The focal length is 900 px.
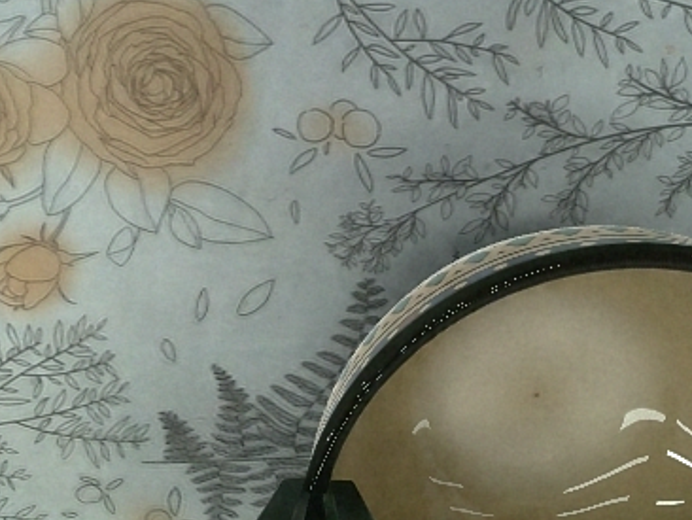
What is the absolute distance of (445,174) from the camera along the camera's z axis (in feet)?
0.707

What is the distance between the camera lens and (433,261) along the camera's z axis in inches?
8.82

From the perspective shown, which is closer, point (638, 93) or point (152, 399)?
point (638, 93)

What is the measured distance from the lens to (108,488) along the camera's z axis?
0.244m

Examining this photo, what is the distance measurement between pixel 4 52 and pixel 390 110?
0.087 m

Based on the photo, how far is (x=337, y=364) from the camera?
9.18 inches

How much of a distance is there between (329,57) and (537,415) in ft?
0.320

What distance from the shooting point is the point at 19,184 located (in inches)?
8.29

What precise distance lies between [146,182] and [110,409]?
63 mm

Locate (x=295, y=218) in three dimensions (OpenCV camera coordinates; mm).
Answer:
(-12, -10, 218)

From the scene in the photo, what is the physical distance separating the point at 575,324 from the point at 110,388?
4.61 inches

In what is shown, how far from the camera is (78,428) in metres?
0.236

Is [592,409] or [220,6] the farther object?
[592,409]

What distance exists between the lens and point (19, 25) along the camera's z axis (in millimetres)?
197

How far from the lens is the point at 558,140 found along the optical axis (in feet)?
0.702

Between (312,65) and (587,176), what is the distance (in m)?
0.071

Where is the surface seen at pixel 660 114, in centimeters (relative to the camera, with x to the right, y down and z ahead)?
(7.4, -3.4, 21.3)

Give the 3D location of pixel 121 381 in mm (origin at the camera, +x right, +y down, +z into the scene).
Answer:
(-57, 31, 232)

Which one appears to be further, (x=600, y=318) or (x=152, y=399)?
(x=152, y=399)

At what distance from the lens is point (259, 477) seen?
245 millimetres

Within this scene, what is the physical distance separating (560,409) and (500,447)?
0.057 feet
